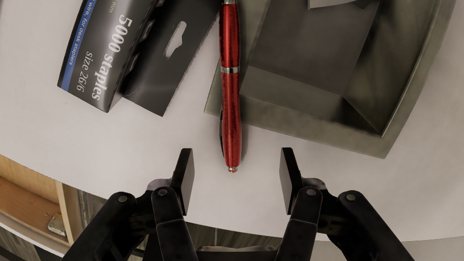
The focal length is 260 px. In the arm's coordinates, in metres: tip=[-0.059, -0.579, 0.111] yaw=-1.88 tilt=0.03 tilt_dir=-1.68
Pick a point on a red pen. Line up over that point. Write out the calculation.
Red pen: at (229, 45)
Going straight down, the gripper lands at: (236, 144)
Gap right in the picture: about -0.004 m
Gap up in the picture: about 0.067 m
Picture right, in the arm's axes = (cos(yaw), sin(yaw)) = (cos(-1.88), sin(-1.88)) = (-0.304, -0.953)
Picture up, in the arm's axes = (-sin(yaw), cos(yaw)) = (0.953, -0.304)
Move = gap right * picture right + gap up * picture up = -0.004 * (-0.304, -0.953) + 0.067 * (0.953, -0.304) = (0.065, -0.017) m
Goal = tip + move = (-0.059, -0.579) + (0.065, -0.017) = (0.006, -0.596) m
Distance to move = sqrt(0.065^2 + (-0.017)^2) = 0.067 m
Lined up before the move (within 0.02 m)? 0.067 >= 0.02, so no
